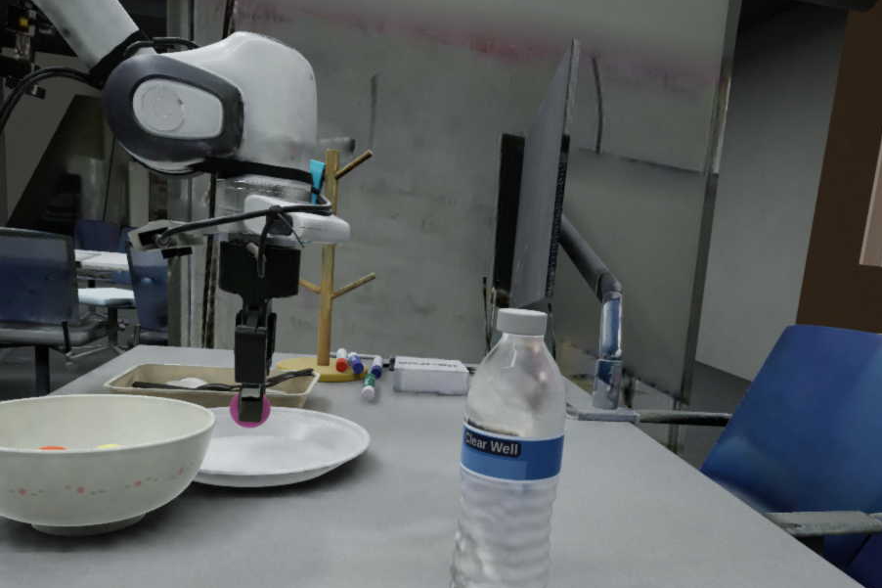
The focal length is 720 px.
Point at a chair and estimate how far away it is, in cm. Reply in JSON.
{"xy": [818, 485], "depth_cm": 113.5}
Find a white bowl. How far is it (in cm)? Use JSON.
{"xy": [83, 484], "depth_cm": 46.7}
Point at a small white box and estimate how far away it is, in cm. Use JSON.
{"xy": [444, 376], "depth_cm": 107.8}
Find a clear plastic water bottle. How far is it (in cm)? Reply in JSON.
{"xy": [531, 441], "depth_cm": 41.5}
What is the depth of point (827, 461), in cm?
114.6
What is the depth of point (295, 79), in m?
0.650
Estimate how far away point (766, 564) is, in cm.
57.9
